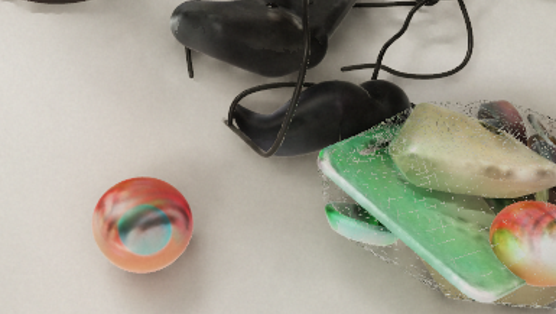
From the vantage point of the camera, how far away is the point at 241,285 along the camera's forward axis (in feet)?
1.470

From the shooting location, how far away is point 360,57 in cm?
54.2

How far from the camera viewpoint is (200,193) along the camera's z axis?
471 millimetres

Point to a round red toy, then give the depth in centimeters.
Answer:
[133, 233], 40.1 centimeters

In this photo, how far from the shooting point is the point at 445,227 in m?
0.412

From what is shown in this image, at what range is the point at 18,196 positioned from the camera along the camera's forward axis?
44.8cm

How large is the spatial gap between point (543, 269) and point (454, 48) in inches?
8.86

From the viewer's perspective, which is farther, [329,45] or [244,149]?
[329,45]

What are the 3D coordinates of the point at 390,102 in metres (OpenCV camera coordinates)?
(0.073, -0.037, 0.476)

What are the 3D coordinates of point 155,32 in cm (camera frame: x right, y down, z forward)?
(-9.3, -9.4, 52.3)

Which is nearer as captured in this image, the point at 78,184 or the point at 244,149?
the point at 78,184

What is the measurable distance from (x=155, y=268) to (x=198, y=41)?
0.168 meters

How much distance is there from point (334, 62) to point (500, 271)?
205mm

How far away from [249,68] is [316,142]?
0.244 ft

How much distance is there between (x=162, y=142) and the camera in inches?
19.02

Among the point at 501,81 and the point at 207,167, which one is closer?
the point at 207,167

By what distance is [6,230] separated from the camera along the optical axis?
0.437 m

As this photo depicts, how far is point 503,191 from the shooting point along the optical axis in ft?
1.420
